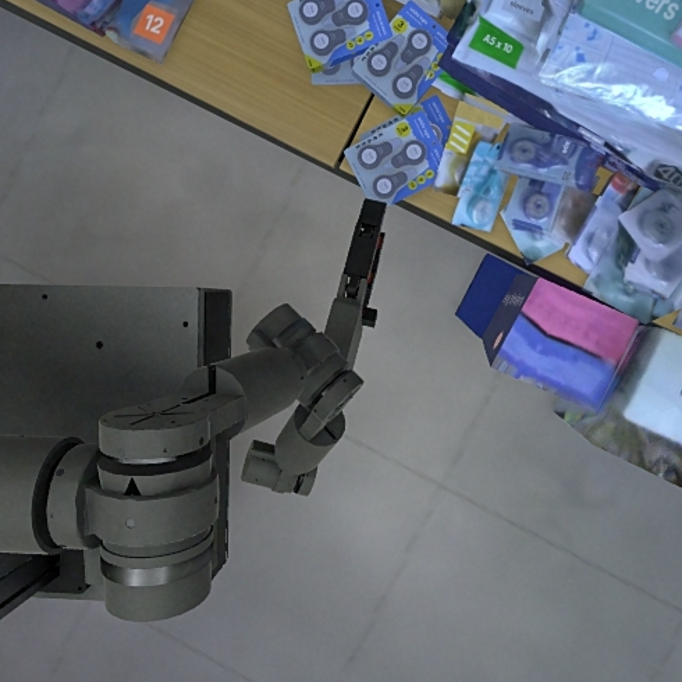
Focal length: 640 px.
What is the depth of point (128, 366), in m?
1.043
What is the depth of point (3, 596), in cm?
89.8
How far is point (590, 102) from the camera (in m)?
1.011
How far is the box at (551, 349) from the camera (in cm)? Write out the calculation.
True size: about 17.7 cm
Endpoints: (536, 386), (576, 293)
Apparent size = sqrt((576 - 536)^2 + (386 - 293)^2) = 101 px
Distance from the camera = focal length * true size / apparent size = 640 * 17.7 / 101 = 112.2 cm
